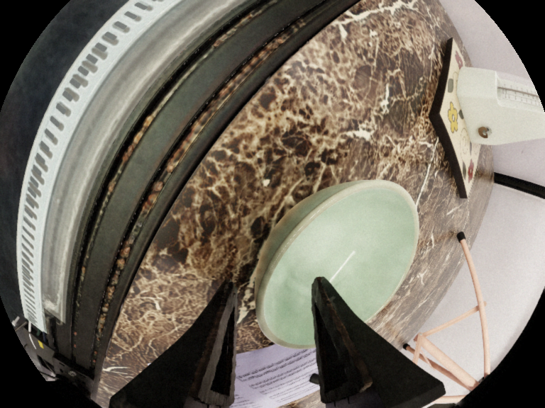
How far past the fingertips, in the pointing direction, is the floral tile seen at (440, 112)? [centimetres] 11.9cm
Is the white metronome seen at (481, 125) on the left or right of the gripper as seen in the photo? Right
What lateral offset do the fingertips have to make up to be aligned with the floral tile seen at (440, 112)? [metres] Right: 0.191m
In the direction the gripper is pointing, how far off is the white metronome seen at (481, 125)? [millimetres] 128mm
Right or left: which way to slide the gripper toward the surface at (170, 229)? Left
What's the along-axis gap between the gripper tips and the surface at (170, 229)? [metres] 0.031m
